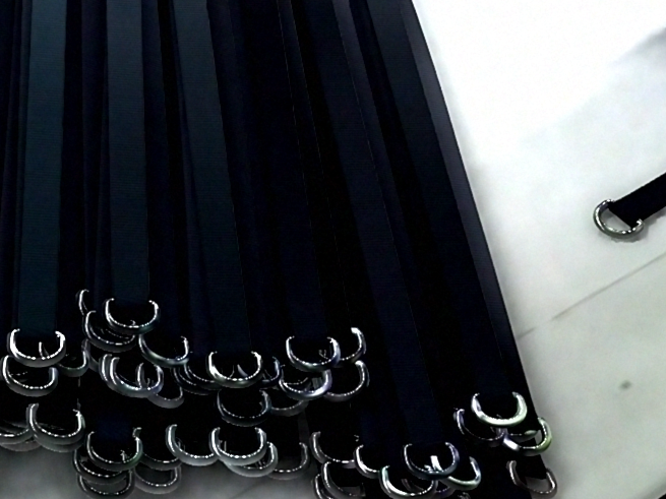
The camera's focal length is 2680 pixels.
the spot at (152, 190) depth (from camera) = 1.22m
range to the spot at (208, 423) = 1.16m
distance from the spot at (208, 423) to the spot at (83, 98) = 0.19m
